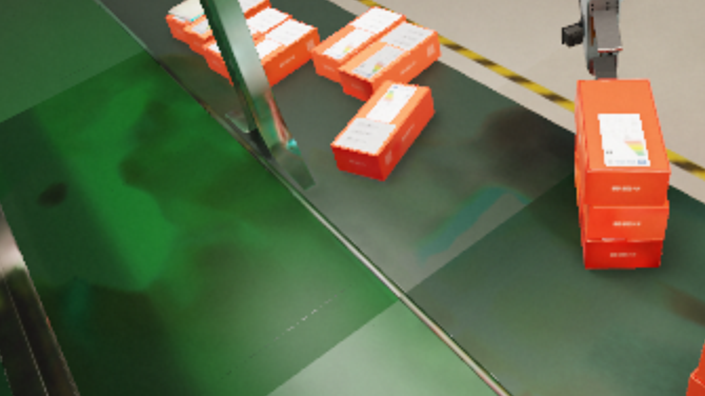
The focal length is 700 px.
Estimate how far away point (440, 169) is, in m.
1.105
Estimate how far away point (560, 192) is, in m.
1.014
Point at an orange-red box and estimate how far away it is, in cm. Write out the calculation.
Pixel: (403, 123)
Endpoints: (360, 111), (408, 147)
Size in pixels = √((408 - 360)² + (147 - 111)²) = 60 px
Physical size ≈ 10.1 cm
Distance = focal length · physical size / size in pixels = 700 · 10.1 / 60 = 117.8 cm
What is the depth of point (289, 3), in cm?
164.6
